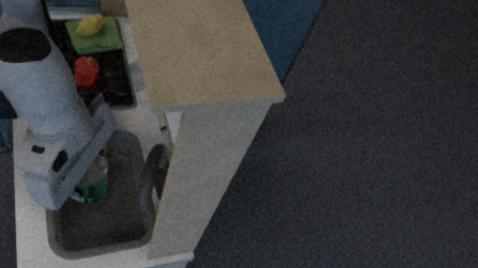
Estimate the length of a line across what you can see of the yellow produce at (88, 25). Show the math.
Actual size: about 5.0 cm
Endpoints: (78, 25), (101, 25)
Size in the image = 101 - 78 = 23 px
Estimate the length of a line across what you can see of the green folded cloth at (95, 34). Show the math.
Actual size: about 11.0 cm
Endpoints: (70, 38), (118, 31)
Size in the image = sqrt((118 - 70)^2 + (38 - 31)^2) = 49 px
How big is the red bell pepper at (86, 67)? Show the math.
Actual size: about 5.6 cm
Endpoints: (86, 57), (86, 85)
Size in the image = 85 - 57 = 28 px
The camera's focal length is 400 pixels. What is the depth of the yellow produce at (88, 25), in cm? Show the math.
Distance = focal length * actual size / size in the image = 400 * 5.0 / 23 = 87.0 cm
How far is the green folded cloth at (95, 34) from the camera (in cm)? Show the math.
Distance = focal length * actual size / size in the image = 400 * 11.0 / 49 = 89.8 cm
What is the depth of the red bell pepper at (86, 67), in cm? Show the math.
Distance = focal length * actual size / size in the image = 400 * 5.6 / 28 = 80.0 cm
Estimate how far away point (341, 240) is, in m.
1.49
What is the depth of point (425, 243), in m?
1.56
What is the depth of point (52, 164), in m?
0.57
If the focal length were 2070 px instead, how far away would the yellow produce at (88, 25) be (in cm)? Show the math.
Distance = focal length * actual size / size in the image = 2070 * 5.0 / 23 = 450.0 cm
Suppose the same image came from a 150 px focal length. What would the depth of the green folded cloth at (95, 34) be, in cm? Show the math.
Distance = focal length * actual size / size in the image = 150 * 11.0 / 49 = 33.7 cm
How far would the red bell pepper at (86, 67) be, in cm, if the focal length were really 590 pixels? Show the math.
Distance = focal length * actual size / size in the image = 590 * 5.6 / 28 = 118.0 cm
